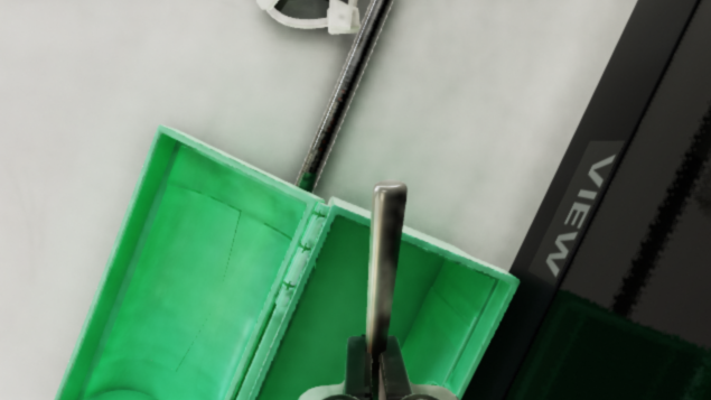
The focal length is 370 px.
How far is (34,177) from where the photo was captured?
0.177 meters

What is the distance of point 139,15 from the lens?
0.172 m

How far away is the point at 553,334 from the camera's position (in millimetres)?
132

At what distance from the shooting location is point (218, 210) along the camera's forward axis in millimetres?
179

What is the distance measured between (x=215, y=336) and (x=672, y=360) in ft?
0.566

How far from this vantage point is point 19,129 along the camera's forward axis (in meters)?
0.173

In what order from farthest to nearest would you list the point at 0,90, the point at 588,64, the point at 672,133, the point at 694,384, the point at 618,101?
the point at 588,64 → the point at 0,90 → the point at 618,101 → the point at 672,133 → the point at 694,384

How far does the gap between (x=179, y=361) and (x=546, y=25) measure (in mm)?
250

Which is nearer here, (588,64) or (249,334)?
(249,334)

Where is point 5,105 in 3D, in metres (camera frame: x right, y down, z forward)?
(-0.161, -0.043, 0.171)

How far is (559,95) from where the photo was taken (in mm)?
196

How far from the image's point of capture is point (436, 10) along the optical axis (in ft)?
0.605

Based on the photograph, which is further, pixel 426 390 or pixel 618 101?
pixel 618 101

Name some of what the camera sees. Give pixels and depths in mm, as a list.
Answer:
- teaspoon (380, 309): 104 mm

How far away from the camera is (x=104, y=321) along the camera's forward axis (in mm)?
166

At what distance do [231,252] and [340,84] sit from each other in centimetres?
9.5

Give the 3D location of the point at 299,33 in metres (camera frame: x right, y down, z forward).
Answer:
(-0.027, -0.080, 0.180)

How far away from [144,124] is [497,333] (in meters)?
0.186
